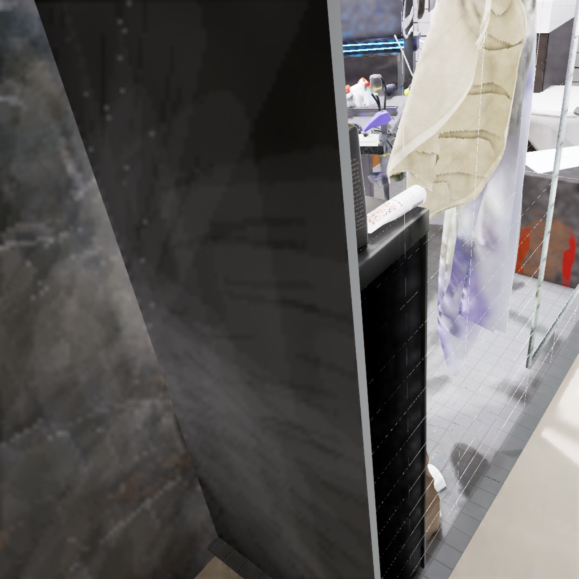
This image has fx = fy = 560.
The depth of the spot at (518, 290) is 217.2 cm.
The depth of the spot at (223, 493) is 125.5 cm.
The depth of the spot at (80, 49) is 74.5 cm.
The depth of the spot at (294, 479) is 98.6 cm.
